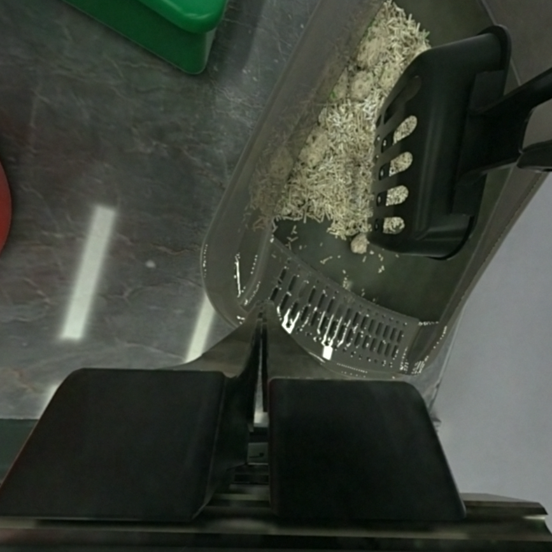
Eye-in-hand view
- Is the spot at (460, 243) farther from the camera than the spot at (355, 502), or is it the other way around?
- the spot at (460, 243)
- Okay, the black litter scoop at (451, 157) versus the spot at (278, 70): which one's closer to the camera?
- the black litter scoop at (451, 157)
- Find the distance between the spot at (84, 280) and the camera. In mm, please.
- ~176 millimeters
- How much distance separates the camera from the spot at (116, 139) in mm?
- ~169 millimeters
